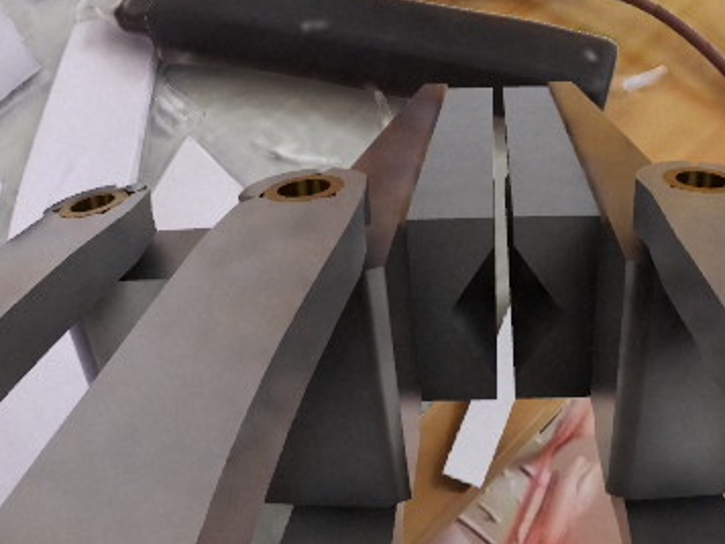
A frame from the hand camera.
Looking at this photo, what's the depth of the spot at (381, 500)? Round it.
2 inches

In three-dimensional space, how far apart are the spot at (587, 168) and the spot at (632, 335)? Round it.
1 inch

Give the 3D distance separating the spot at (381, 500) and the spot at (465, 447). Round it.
3 inches

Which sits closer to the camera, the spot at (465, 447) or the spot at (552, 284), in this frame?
The spot at (552, 284)

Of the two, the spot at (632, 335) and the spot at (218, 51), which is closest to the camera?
The spot at (632, 335)

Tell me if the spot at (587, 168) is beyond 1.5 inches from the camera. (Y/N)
Y

